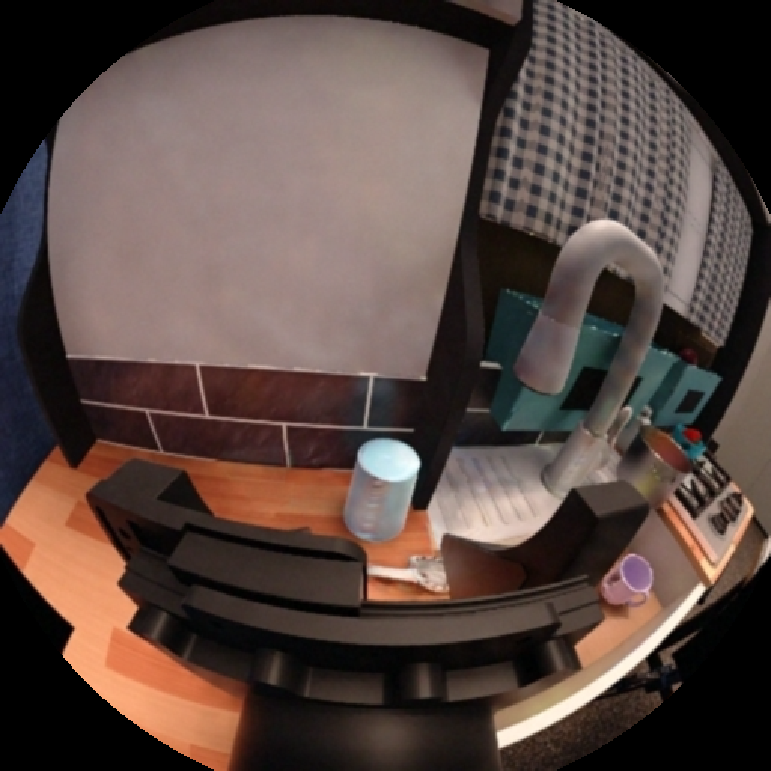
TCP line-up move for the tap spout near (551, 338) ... right 10 cm, up 11 cm
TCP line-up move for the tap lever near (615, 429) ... right 24 cm, up 1 cm
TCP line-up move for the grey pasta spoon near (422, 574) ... right 3 cm, down 5 cm
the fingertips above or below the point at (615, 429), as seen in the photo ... below
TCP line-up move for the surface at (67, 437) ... left 28 cm, up 3 cm
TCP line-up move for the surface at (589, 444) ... right 19 cm, up 0 cm
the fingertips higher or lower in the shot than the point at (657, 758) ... higher
